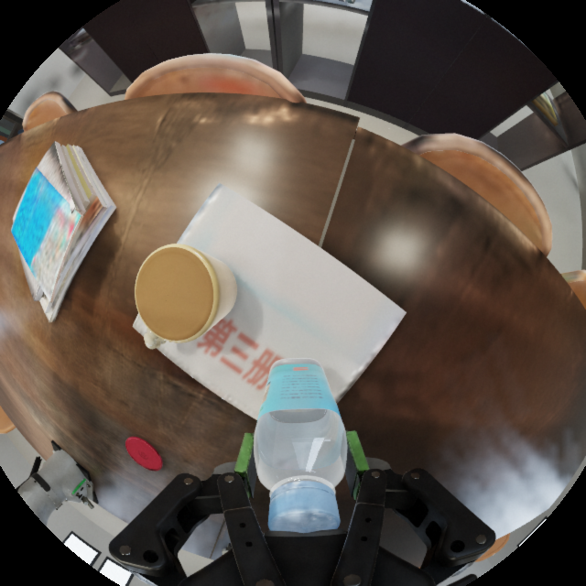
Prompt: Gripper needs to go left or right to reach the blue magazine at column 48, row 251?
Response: Left.

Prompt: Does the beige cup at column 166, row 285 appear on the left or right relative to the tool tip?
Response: Left.

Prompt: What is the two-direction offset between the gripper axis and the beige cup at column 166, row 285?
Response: Left by 11.8 cm; up by 9.9 cm.

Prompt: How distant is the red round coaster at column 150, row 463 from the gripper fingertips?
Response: About 43.4 cm.

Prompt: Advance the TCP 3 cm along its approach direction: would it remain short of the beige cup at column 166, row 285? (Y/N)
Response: Y.

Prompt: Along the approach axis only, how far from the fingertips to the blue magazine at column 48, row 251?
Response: About 9.9 cm.

